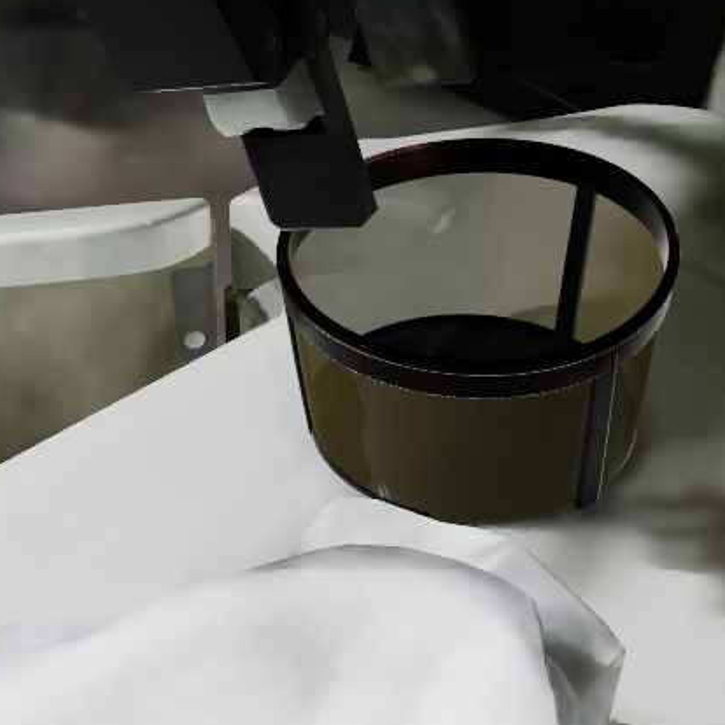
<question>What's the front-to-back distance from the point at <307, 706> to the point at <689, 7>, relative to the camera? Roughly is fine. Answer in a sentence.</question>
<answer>From the viewpoint, the point at <689, 7> is farther than the point at <307, 706> by approximately 200 cm.</answer>
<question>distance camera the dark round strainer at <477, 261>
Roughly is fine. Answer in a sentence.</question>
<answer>The scene depth at the dark round strainer at <477, 261> is 60 cm.</answer>
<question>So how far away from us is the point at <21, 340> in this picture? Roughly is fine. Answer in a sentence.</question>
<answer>The z-distance from the camera to the point at <21, 340> is 72 cm.</answer>
